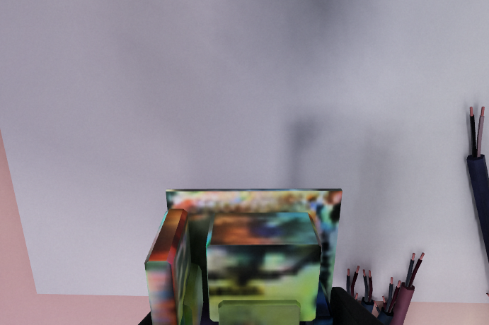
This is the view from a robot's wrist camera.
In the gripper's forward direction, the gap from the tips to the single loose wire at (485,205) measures 0.052 meters.
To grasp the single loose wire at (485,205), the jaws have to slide right.
